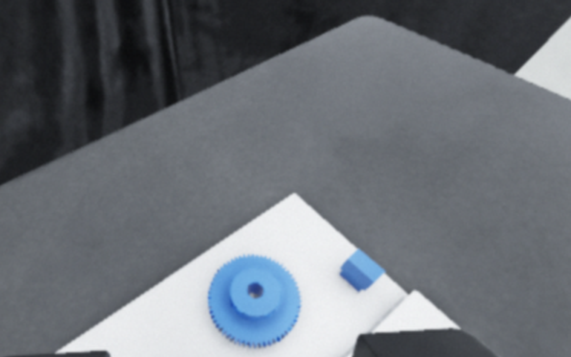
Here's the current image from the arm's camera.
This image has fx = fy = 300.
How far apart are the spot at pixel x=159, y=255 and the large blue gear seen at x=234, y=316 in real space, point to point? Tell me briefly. They're about 0.079 m apart.
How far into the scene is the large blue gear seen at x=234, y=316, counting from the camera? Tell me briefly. Around 0.181 m.
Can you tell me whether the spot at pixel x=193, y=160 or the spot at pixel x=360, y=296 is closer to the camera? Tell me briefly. The spot at pixel x=360, y=296 is closer.
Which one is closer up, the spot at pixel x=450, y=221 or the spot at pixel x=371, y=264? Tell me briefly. It looks like the spot at pixel x=371, y=264 is nearer.
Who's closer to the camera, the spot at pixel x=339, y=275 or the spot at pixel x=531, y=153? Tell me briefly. The spot at pixel x=339, y=275.
